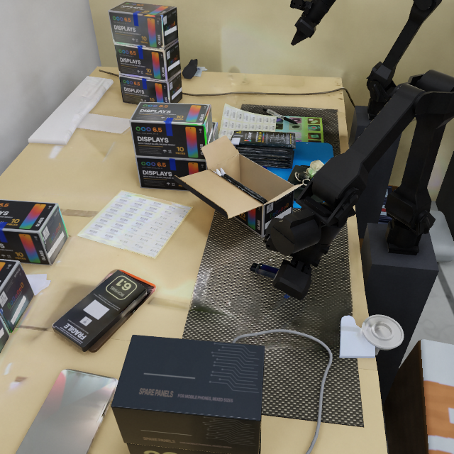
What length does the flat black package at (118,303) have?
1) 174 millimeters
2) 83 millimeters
1) 174 millimeters
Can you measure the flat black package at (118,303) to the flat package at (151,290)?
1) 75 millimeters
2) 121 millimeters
1) 75 millimeters
